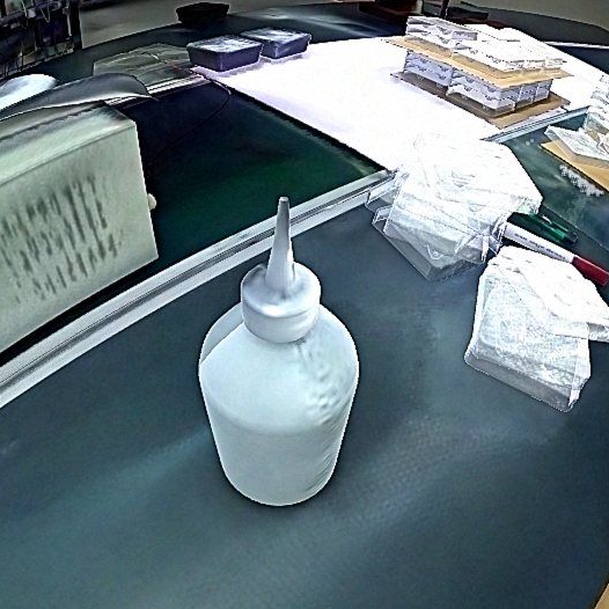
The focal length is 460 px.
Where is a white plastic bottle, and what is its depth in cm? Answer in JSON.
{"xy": [302, 413], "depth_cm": 19.3}
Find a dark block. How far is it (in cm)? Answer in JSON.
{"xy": [290, 41], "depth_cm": 73.4}
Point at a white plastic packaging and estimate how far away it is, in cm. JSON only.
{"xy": [588, 315], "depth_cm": 35.4}
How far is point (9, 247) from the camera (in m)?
0.263
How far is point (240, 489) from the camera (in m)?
0.270
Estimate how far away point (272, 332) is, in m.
0.176
